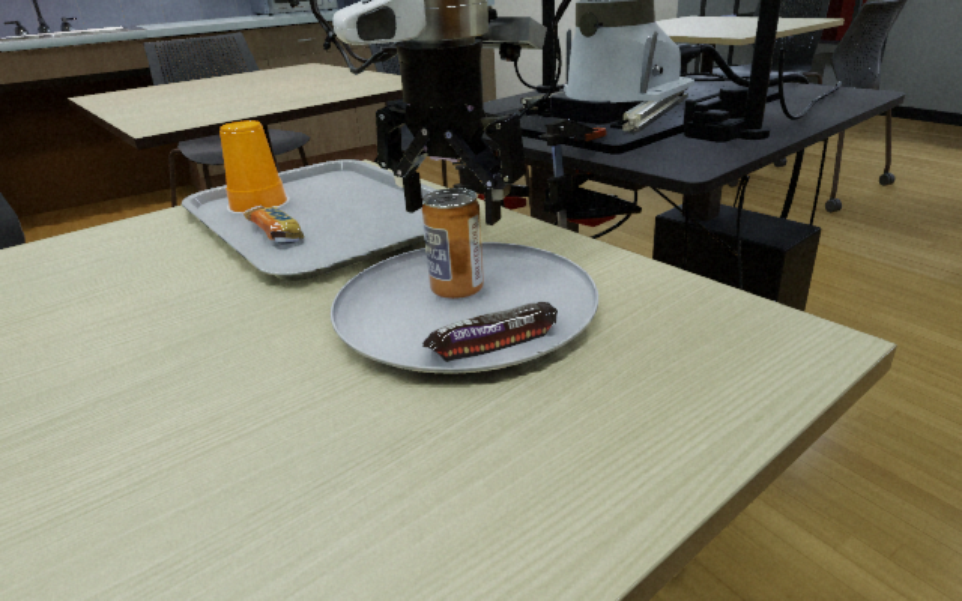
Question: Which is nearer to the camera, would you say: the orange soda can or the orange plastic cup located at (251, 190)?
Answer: orange soda can

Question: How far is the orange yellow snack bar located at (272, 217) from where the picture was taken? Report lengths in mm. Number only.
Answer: 823

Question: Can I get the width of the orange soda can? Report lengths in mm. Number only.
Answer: 57

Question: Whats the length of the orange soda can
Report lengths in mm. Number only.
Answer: 115

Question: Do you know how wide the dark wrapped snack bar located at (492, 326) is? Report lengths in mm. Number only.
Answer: 35

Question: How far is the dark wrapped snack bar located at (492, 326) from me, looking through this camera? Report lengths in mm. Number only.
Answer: 557

